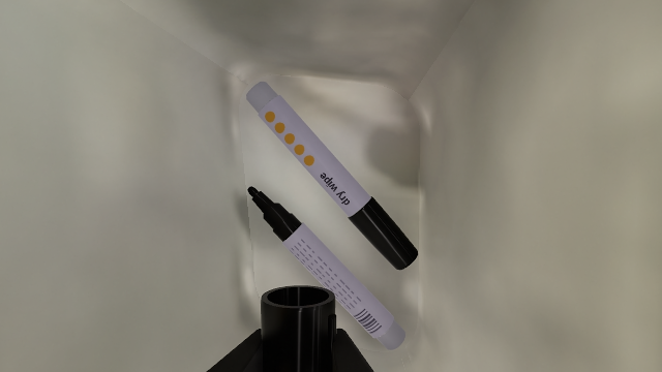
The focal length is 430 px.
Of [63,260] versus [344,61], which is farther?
[344,61]

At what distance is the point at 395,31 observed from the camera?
0.572 feet

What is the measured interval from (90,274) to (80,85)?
59 mm

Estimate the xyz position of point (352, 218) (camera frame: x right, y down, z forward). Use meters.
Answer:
(0.012, 0.018, 0.236)

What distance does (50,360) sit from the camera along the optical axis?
0.123 metres

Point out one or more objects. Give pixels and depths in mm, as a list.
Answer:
- marker (286, 228): 235 mm

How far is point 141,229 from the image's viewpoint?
16.0cm

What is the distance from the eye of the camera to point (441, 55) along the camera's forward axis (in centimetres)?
17.7

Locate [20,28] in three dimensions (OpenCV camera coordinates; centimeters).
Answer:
(-8.0, -4.1, 11.2)

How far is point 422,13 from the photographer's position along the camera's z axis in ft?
0.517

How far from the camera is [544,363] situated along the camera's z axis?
10.7cm

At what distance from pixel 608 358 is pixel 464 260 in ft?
0.265

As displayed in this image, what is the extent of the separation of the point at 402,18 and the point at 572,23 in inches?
3.08

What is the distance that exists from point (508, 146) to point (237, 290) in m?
0.159

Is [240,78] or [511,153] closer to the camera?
[511,153]

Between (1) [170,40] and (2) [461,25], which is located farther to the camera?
(1) [170,40]

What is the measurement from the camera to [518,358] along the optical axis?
0.120 m

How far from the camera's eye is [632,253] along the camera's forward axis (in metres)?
0.077
